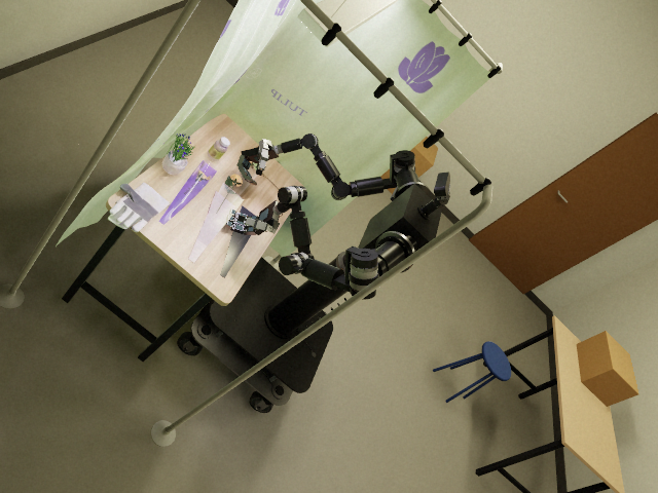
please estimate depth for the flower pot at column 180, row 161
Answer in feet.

Approx. 7.6 ft

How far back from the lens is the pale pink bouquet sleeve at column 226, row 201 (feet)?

Approx. 7.8 ft

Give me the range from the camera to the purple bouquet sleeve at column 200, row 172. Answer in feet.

Approx. 7.9 ft

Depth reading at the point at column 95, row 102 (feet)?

Approx. 10.9 ft

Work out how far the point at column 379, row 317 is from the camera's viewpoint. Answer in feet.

Approx. 13.2 ft

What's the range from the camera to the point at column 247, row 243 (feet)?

Approx. 7.9 ft

